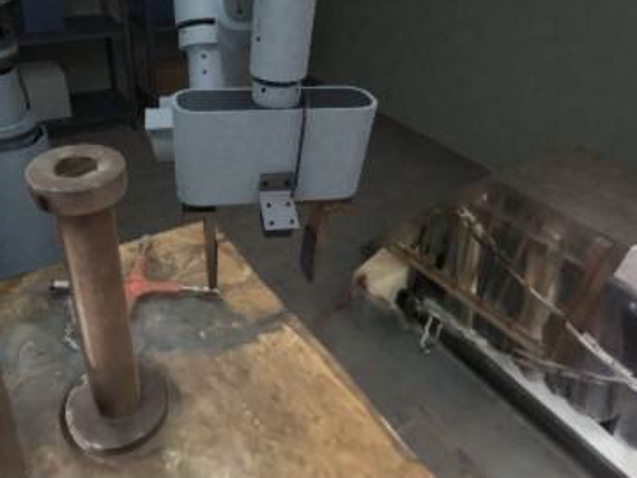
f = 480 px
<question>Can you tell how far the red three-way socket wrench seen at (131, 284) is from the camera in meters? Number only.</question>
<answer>0.55</answer>
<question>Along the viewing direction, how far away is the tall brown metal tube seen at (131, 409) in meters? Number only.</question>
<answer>0.43</answer>
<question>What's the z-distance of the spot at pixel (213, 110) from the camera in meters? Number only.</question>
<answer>0.33</answer>
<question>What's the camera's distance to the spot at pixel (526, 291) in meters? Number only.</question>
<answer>1.37</answer>
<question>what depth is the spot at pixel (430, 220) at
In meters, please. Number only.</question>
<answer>1.56</answer>
